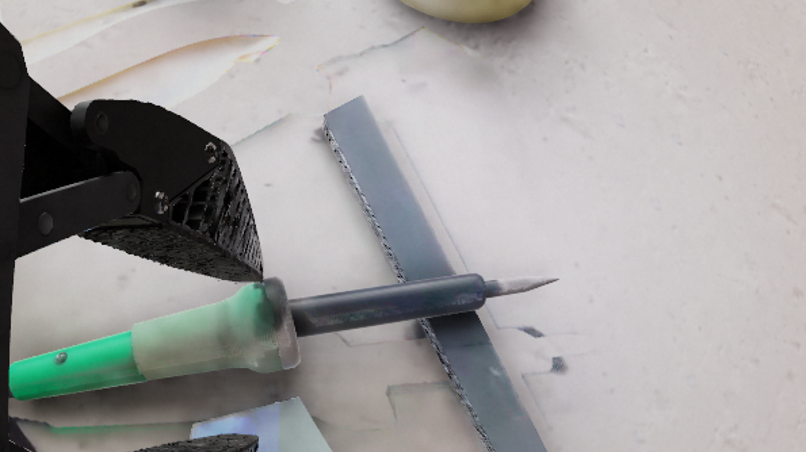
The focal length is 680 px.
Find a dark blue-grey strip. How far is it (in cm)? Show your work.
Position in the image: (485, 405)
Edges: (468, 416), (517, 391)
Size in the image = sqrt((517 - 468)^2 + (416 - 391)^2) = 55 px
Actual size: about 2.1 cm
Distance from the camera = focal length * actual size / size in the image = 680 * 2.1 / 55 = 26.0 cm
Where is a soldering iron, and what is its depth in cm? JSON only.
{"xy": [264, 336], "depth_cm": 21.2}
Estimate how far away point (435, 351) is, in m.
0.26
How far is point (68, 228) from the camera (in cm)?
9.8
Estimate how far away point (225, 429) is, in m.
0.23
